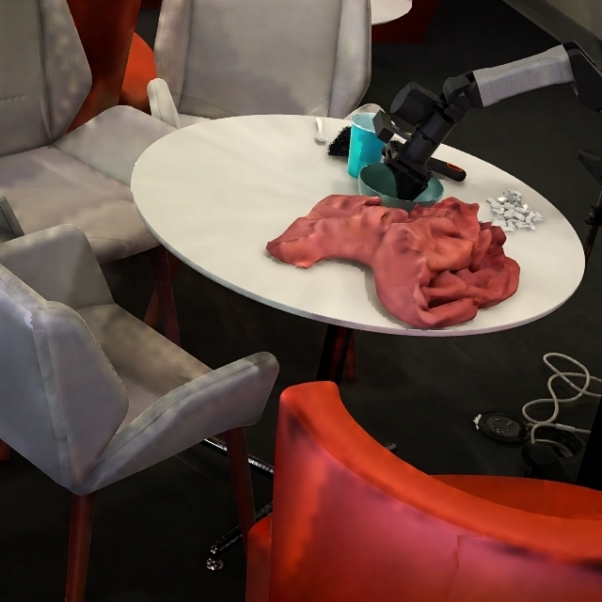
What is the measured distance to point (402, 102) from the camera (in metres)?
3.355

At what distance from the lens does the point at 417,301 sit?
3081 millimetres

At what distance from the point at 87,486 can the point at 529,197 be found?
1.191 metres

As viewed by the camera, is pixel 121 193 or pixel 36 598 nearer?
pixel 36 598

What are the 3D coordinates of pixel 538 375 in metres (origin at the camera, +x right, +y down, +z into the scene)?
(0.617, 0.194, 4.570)

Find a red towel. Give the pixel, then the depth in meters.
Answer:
(437, 282), 3.170 meters

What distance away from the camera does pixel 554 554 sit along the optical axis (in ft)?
8.423

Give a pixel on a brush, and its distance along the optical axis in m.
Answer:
[453, 172], 3.683 m

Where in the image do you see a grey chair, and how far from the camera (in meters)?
(125,410), 2.967 meters

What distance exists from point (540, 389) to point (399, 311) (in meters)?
1.492

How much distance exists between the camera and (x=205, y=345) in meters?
4.400

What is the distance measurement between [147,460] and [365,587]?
56.5 centimetres

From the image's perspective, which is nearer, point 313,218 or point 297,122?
point 313,218

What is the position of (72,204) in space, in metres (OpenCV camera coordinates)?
(-0.507, -0.214, 3.907)

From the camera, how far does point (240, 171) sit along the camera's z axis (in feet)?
11.644

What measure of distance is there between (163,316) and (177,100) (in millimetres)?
673

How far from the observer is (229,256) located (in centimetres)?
321.9

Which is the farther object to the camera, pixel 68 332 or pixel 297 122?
pixel 297 122

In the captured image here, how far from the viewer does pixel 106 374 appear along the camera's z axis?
289.7cm

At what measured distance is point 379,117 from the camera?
3.409 m
